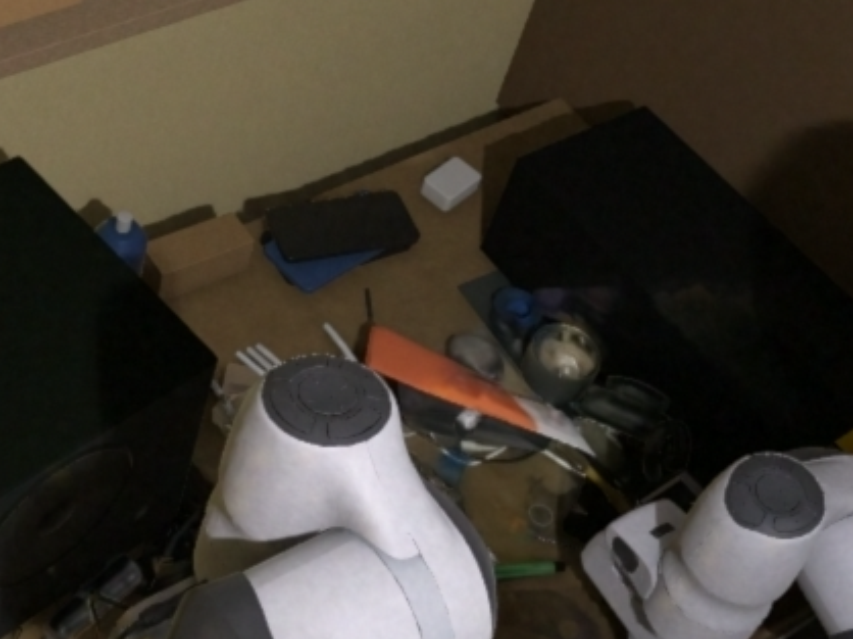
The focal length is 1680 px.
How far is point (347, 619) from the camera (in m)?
0.826
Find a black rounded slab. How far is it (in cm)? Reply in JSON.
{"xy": [327, 233], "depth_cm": 175.0}
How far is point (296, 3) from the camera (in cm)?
172.2
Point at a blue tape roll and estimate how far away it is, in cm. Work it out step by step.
Location: (531, 307)
Edge pixels: (491, 302), (536, 325)
Size in the image = √((536 − 491)² + (325 − 302)²) = 51 px
Actual size ≈ 5.0 cm
Distance from the camera = focal length × actual size / size in the image = 1680 × 5.0 / 51 = 164.7 cm
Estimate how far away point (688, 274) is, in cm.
162.7
